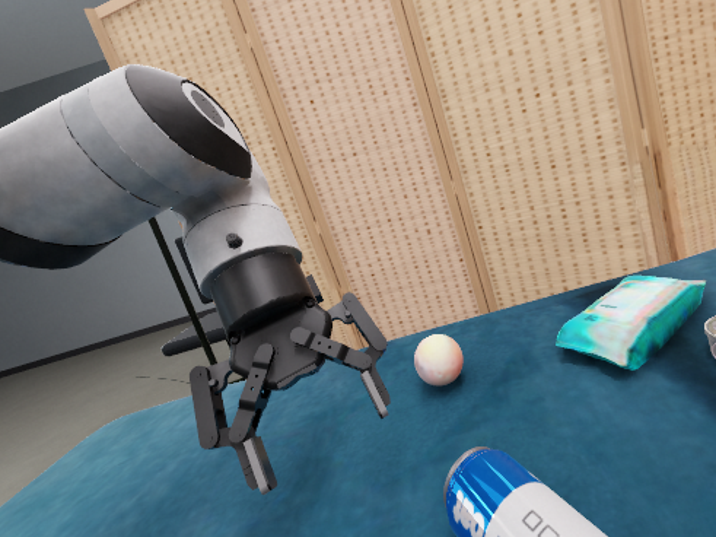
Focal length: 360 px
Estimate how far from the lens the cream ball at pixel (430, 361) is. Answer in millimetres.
448 mm

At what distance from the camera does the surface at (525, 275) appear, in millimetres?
1109 mm

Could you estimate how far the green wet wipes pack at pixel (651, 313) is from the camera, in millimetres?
372 mm

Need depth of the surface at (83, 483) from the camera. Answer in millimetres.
612 mm

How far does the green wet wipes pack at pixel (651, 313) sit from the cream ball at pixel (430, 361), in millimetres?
268 mm

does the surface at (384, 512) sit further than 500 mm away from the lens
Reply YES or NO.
NO

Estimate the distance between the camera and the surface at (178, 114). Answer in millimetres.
270 mm

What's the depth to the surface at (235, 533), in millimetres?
399 mm

